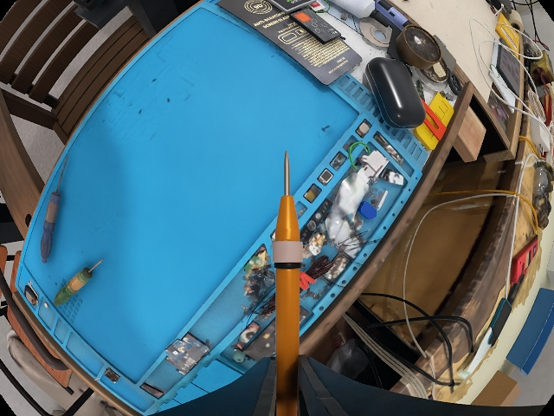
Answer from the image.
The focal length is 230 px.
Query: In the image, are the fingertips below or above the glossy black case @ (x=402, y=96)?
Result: below
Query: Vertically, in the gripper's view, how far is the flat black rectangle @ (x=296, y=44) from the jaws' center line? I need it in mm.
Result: 226 mm up
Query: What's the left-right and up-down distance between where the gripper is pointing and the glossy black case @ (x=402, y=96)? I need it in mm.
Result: 113 mm to the right; 168 mm up
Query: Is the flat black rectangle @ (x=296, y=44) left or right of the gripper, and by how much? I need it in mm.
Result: 16 mm to the right
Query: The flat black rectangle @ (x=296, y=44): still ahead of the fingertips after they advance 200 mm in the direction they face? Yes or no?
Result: no
